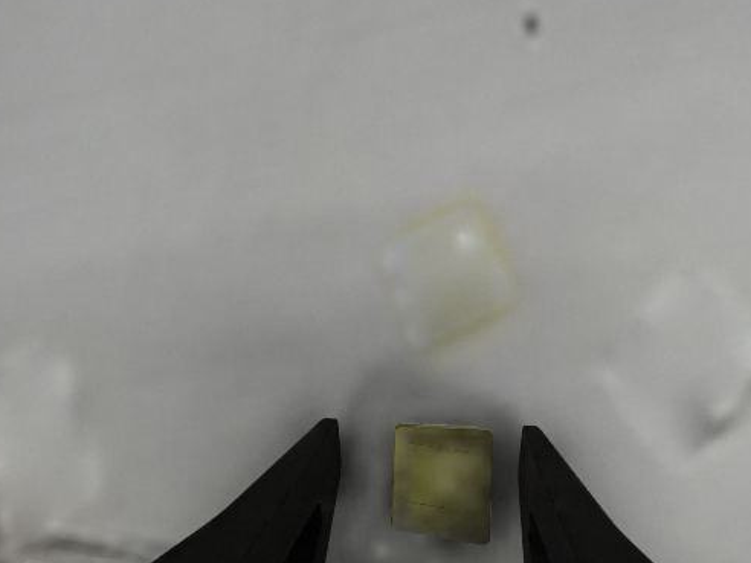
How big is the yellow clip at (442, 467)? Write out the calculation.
Real size ≈ 2.2 cm
Edges: (440, 537), (444, 424)
Apparent size = √((444 − 440)² + (537 − 424)²) = 113 px
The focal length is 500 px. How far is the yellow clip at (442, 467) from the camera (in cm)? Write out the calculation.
Depth = focal length × real size / apparent size = 500 × 2.2 / 113 = 9.7 cm
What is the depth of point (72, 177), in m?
0.113
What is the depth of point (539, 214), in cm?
11.0
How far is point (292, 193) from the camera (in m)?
0.112
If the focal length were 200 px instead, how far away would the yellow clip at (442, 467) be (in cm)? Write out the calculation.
Depth = focal length × real size / apparent size = 200 × 2.2 / 113 = 3.9 cm
